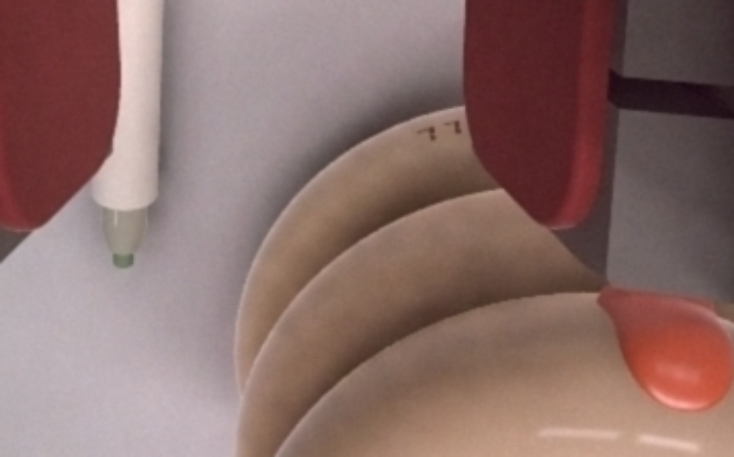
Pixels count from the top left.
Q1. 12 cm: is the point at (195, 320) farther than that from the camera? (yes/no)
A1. yes

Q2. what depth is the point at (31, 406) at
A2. 29.1 cm

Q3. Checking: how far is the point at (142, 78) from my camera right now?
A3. 24.1 cm

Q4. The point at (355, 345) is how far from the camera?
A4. 21.1 cm

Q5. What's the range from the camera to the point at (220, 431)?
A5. 29.9 cm

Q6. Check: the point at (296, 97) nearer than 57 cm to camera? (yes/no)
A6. yes

